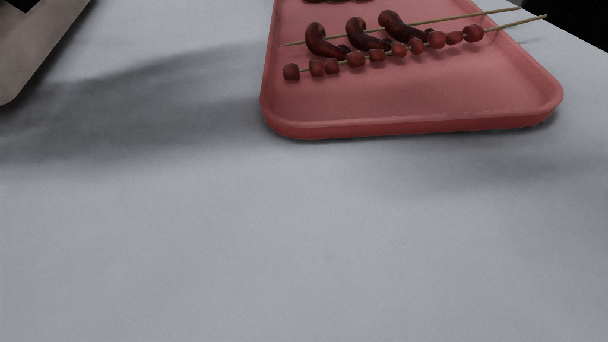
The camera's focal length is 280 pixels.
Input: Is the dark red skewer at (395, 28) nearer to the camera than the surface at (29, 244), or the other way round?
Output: Out of the surface at (29, 244) and the dark red skewer at (395, 28), closest to the camera is the surface at (29, 244).
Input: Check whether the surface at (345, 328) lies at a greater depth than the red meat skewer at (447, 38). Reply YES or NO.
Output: NO
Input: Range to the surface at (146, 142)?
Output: Seen from the camera, the surface at (146, 142) lies at a depth of 207 mm.
